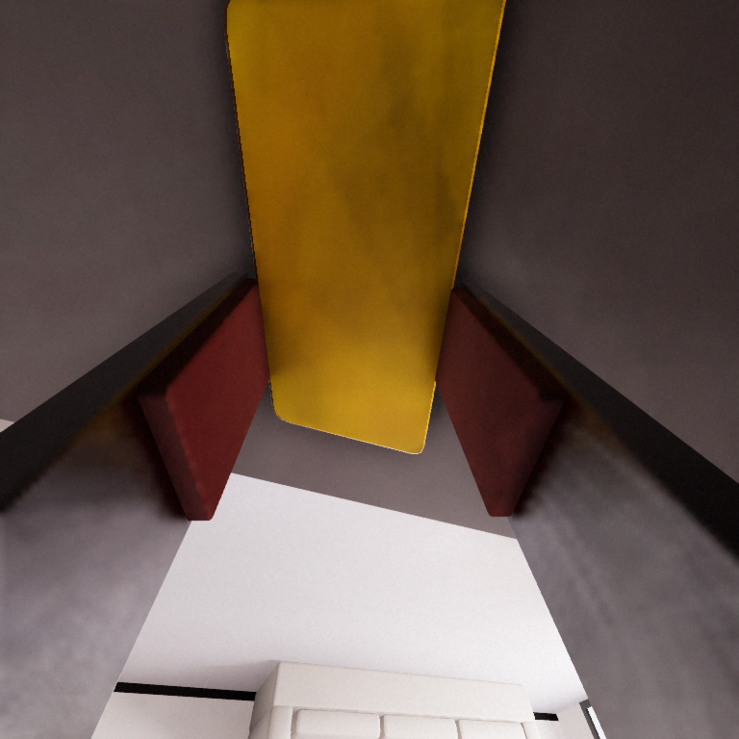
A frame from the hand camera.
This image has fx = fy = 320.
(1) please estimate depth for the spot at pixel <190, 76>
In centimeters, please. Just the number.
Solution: 5.8
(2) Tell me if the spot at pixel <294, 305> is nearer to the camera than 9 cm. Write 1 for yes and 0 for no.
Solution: 1
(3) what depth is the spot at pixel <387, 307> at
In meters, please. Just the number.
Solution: 0.070
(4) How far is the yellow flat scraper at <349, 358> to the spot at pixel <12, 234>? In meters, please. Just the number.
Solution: 0.080
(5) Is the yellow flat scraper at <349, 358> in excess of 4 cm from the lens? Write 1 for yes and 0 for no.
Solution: 1
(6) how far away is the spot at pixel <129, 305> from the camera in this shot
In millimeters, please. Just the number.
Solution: 80
